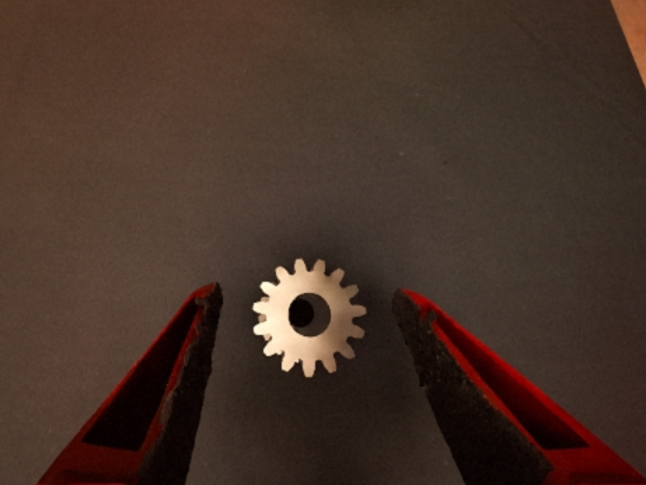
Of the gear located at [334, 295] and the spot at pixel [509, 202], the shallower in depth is the gear located at [334, 295].
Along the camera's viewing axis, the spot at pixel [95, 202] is 5.4 inches out.
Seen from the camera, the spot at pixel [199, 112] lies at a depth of 6.5 inches.
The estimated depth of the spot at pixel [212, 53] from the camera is 7.0 inches.
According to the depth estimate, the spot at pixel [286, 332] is 3.6 inches from the camera.
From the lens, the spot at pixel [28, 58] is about 6.0 inches away.
